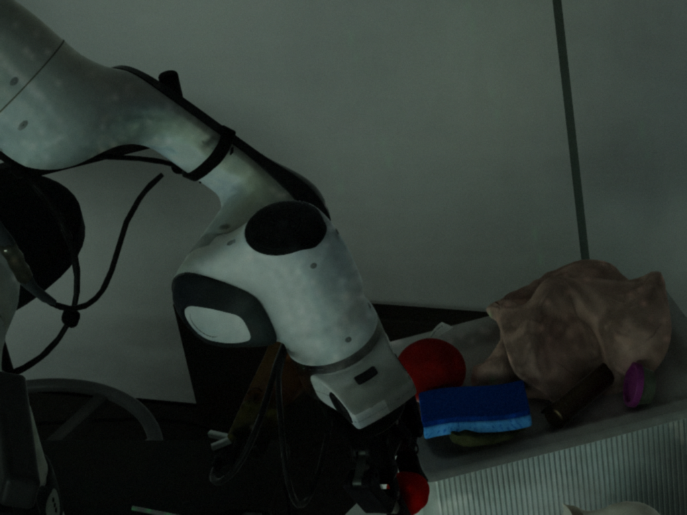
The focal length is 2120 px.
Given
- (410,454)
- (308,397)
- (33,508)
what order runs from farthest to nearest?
(308,397), (410,454), (33,508)

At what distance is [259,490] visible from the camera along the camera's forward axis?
95.92 inches

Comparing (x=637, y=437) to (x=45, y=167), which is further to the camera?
(x=637, y=437)

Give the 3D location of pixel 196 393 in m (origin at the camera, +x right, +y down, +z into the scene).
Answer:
(-0.263, 0.245, 3.811)

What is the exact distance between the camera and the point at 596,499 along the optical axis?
2183mm

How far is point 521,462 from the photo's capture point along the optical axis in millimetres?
2142

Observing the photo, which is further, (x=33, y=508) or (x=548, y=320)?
(x=548, y=320)

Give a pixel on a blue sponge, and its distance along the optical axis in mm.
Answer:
(502,412), 2142 mm

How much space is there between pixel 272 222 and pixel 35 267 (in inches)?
47.88

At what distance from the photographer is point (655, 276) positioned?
2.232m

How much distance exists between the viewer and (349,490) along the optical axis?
1.950 m

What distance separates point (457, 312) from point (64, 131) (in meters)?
1.767

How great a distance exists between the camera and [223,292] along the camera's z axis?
1.870 metres

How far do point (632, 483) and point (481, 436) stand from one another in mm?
171

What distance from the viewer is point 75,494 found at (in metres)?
2.489

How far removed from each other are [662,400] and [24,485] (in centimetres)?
75.7

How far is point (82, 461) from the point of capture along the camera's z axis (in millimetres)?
2543

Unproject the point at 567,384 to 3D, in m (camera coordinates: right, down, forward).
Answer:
(0.236, 0.133, 2.228)
